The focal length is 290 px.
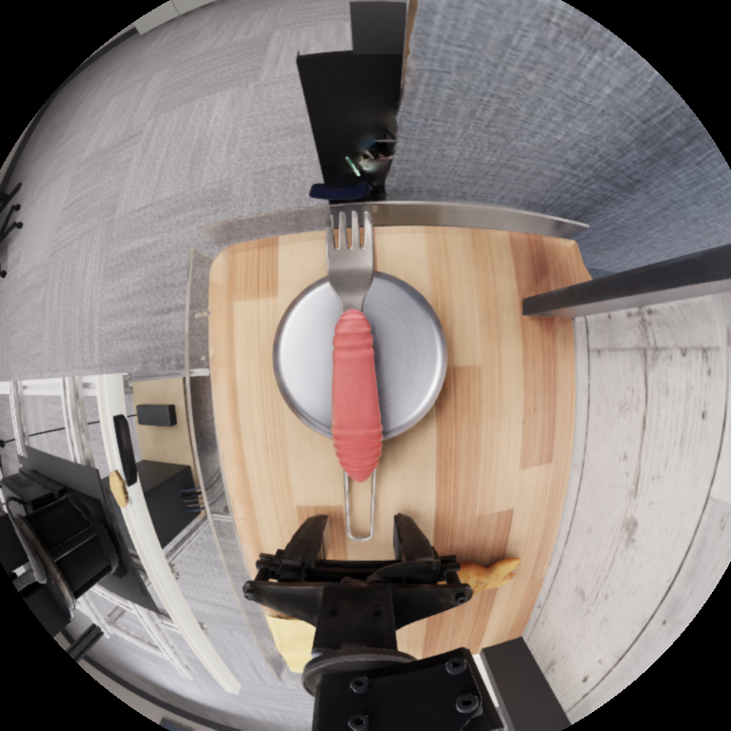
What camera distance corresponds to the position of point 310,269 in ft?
0.542

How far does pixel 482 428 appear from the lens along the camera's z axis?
0.168 meters

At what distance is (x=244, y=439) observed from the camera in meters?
0.167

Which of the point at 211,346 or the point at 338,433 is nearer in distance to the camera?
the point at 338,433

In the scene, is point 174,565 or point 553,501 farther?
point 174,565

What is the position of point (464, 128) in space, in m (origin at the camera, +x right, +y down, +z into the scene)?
(0.046, -0.110, 0.095)

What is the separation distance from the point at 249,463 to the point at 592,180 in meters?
0.286

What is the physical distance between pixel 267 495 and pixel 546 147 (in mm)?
264

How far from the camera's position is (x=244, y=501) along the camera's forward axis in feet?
0.552

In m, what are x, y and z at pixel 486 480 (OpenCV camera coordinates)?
(0.081, 0.076, 0.168)

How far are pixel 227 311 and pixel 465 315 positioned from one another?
0.149 metres

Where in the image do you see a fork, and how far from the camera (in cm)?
(343, 264), 13.7 cm

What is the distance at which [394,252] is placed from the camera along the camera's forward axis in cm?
16.5

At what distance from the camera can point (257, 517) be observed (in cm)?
16.9

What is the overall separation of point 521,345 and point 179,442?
852 millimetres

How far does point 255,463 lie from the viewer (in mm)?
168

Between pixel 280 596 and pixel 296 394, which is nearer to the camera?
pixel 280 596

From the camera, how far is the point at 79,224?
2.460 feet
